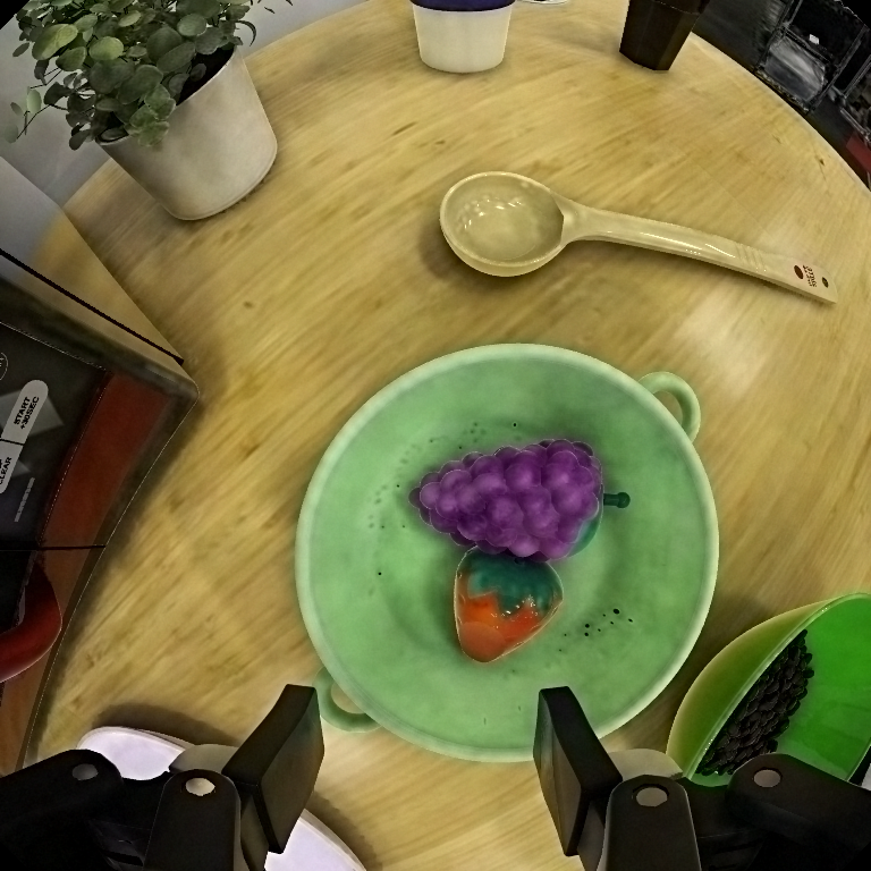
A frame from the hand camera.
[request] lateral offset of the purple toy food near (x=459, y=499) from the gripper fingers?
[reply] From here, 1.1 cm right.
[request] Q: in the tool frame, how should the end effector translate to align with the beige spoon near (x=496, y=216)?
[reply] Go 3.5 cm right and 20.1 cm up.
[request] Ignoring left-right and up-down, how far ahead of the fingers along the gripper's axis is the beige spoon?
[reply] I'd say 9.9 cm.
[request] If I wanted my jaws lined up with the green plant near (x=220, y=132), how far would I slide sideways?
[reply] Just about 11.8 cm left.
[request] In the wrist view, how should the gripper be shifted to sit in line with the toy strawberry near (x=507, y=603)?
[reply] Adjust 2.7 cm right and 1.5 cm up.
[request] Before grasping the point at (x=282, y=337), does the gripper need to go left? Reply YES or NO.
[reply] YES
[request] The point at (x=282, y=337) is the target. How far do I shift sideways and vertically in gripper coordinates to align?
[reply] Shift 7.9 cm left and 13.3 cm up.
